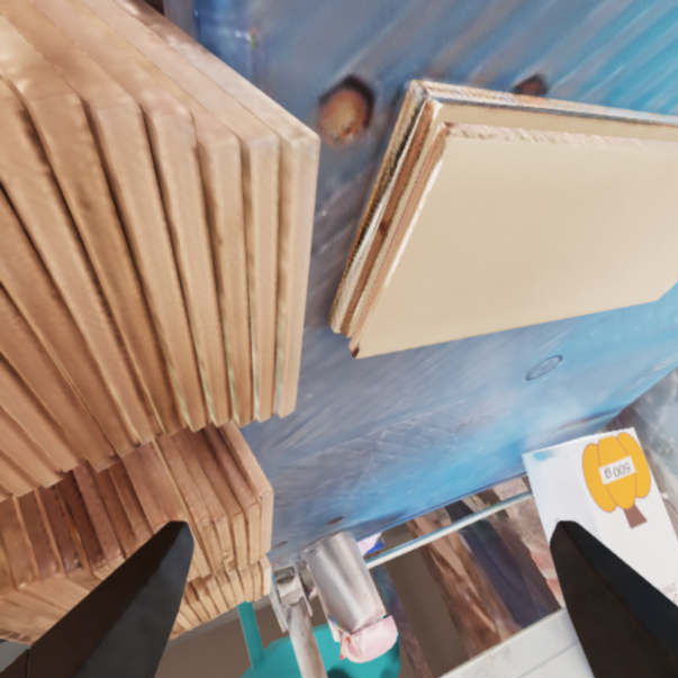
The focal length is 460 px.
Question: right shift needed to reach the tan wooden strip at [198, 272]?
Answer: No.

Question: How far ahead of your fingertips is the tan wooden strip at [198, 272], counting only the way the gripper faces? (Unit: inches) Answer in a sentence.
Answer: Looking down the gripper's axis, the fingertips are behind the tan wooden strip at [198, 272] by 1.2 in.

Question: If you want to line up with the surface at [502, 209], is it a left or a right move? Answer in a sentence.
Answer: With respect to the fingers, the surface at [502, 209] is located on the right.

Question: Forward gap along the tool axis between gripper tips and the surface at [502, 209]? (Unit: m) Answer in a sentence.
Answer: Counting only the direction the gripper points, the surface at [502, 209] is ahead of the jaw tips by 0.108 m.

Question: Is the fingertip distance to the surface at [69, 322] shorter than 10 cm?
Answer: Yes.

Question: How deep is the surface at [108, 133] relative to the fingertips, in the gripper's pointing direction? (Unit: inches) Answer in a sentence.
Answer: Looking down the gripper's axis, the fingertips are behind the surface at [108, 133] by 0.6 in.

